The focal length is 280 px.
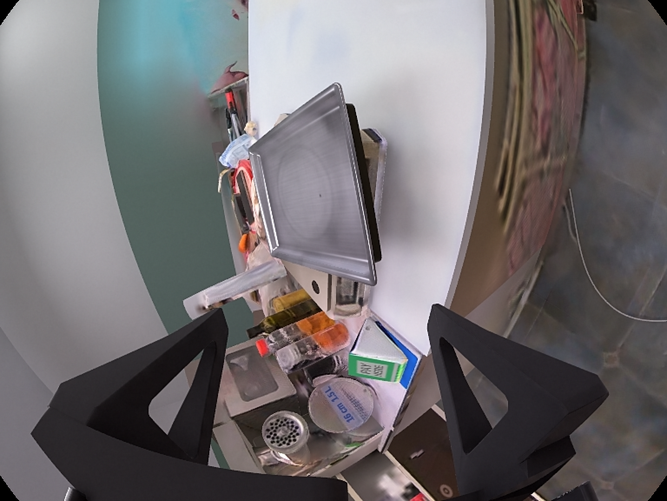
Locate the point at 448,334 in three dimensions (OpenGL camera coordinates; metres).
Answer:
(0.043, -0.031, -0.093)

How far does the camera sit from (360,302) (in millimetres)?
523

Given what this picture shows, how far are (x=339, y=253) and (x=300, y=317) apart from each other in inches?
14.40

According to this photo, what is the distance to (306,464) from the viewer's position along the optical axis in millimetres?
548

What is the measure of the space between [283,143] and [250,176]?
30.7cm

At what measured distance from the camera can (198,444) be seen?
0.245ft

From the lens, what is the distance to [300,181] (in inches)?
17.03

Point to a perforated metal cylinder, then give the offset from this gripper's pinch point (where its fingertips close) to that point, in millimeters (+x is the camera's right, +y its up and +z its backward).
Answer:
[281,427], offset (-104, -336, -371)

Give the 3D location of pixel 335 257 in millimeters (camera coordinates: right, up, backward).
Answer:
(3, -11, -409)

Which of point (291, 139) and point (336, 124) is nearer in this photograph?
point (336, 124)

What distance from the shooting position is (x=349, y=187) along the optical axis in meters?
0.336

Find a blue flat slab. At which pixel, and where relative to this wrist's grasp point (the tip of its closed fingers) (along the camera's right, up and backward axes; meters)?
(409,367), offset (0.147, -0.193, -0.368)

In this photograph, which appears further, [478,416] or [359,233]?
[359,233]

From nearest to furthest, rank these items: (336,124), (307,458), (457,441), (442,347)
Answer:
(457,441) → (442,347) → (336,124) → (307,458)

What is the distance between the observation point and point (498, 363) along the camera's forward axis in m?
0.061

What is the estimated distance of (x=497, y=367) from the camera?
2.44 inches

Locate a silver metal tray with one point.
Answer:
[298, 223]

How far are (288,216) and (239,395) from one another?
17.79 inches

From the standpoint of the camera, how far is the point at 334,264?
39.7 centimetres

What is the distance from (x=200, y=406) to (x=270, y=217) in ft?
1.699
